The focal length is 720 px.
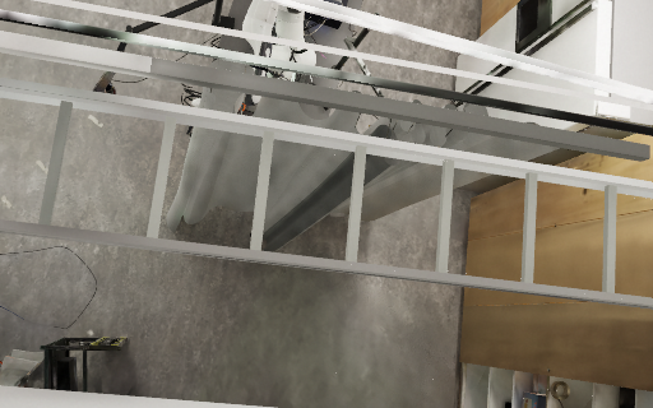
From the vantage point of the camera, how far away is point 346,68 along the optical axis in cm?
456.5

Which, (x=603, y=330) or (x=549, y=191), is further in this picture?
(x=549, y=191)

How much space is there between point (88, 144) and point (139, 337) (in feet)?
3.745

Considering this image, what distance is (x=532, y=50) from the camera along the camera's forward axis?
11.654ft

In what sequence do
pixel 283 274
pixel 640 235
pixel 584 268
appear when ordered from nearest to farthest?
1. pixel 640 235
2. pixel 584 268
3. pixel 283 274

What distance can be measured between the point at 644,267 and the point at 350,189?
1.252m

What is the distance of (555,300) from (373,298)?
129.7cm

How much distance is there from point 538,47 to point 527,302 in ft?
4.112

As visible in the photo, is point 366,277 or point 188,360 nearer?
point 188,360

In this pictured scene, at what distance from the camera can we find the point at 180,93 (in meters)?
4.310

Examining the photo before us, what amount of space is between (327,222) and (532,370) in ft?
4.975

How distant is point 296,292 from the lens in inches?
167.69

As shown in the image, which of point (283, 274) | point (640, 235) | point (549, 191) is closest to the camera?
point (640, 235)

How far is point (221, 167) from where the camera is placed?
247.5cm

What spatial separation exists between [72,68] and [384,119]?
2.836m

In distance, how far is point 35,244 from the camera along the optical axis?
3.993 metres

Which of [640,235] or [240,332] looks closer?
[640,235]

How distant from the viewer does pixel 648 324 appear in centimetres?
265.7

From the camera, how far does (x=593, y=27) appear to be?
3.046m

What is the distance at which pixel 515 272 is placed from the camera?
374.2 cm

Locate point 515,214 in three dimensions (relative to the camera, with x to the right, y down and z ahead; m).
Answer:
(1.009, 0.058, 3.833)

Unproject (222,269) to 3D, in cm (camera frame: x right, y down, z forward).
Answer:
(-60.5, 38.3, 418.9)

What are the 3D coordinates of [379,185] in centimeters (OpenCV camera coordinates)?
(23.3, -8.2, 317.3)
